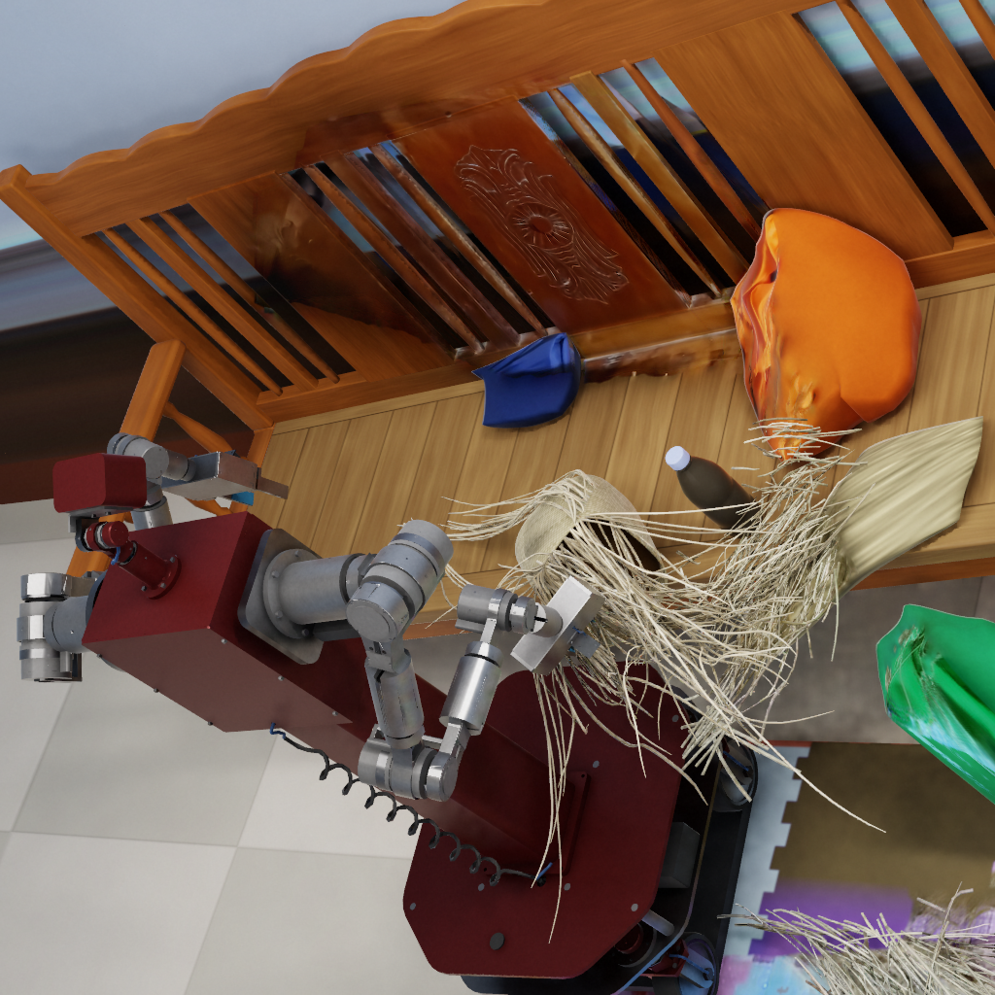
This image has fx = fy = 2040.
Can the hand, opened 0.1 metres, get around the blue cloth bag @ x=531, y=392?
No.

